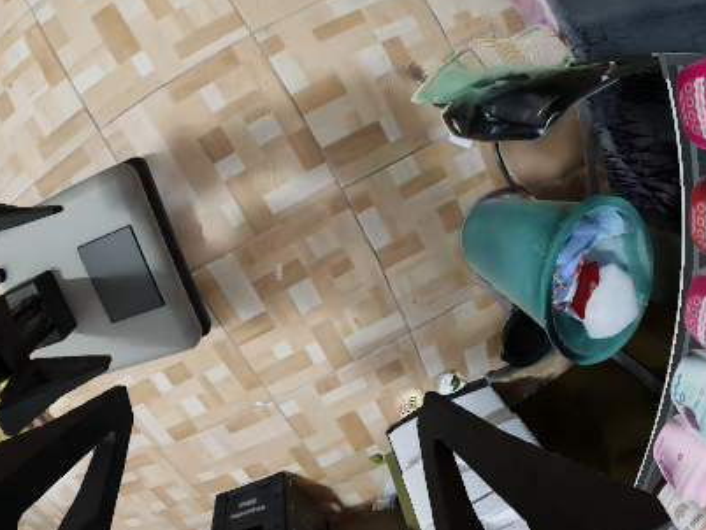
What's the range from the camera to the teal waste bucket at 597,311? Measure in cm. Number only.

71.1

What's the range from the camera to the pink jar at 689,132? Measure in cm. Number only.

34.2

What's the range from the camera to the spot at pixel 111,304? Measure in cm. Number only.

77.2

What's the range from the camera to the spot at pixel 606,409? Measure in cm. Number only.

111.8

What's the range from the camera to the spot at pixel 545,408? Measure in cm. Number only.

127.2

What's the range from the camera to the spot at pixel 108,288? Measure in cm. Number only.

76.1

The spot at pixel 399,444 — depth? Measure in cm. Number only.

116.4

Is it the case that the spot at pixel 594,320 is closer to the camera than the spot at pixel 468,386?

yes

